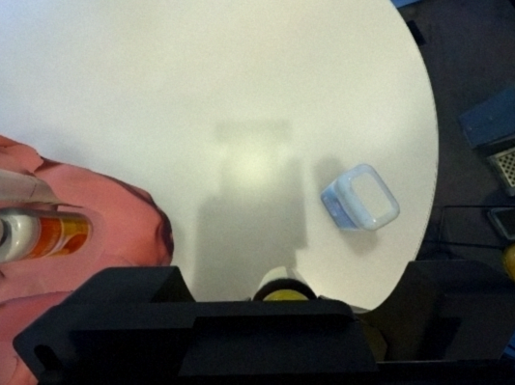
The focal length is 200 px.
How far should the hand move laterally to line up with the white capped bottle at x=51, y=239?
left by 9.9 inches
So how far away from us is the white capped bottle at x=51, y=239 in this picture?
approximately 8.5 inches
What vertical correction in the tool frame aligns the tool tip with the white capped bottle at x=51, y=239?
up by 0.1 inches
